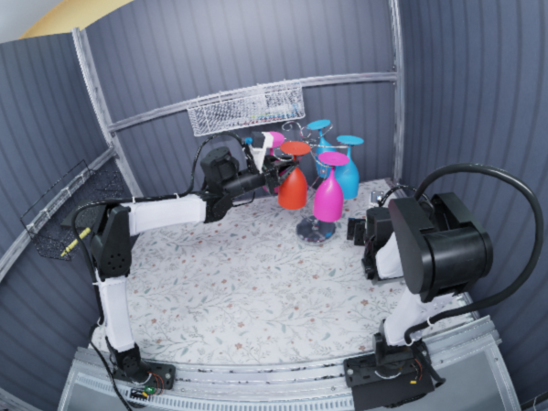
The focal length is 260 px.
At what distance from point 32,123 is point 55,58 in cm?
28.1

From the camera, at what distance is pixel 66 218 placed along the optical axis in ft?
2.122

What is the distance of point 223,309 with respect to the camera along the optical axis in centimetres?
67.1

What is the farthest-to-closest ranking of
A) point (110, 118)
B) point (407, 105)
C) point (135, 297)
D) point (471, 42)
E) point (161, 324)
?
point (110, 118) > point (407, 105) > point (135, 297) > point (161, 324) > point (471, 42)

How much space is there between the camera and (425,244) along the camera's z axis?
217mm

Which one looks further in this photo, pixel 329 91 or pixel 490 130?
pixel 329 91

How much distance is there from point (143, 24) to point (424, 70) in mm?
993

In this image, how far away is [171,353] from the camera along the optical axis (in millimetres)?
568

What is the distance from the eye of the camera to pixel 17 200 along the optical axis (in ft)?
1.545

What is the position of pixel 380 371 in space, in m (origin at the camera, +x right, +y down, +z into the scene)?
(0.224, 0.351, 0.432)

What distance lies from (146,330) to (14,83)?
865 millimetres

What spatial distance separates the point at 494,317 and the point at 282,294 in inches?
23.44

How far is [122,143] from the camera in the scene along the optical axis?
97.6cm

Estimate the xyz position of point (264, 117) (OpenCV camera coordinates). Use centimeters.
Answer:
(-3.1, -29.6, 82.9)

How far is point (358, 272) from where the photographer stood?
694mm

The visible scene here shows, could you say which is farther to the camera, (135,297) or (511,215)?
(135,297)

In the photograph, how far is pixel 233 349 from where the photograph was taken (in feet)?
1.859
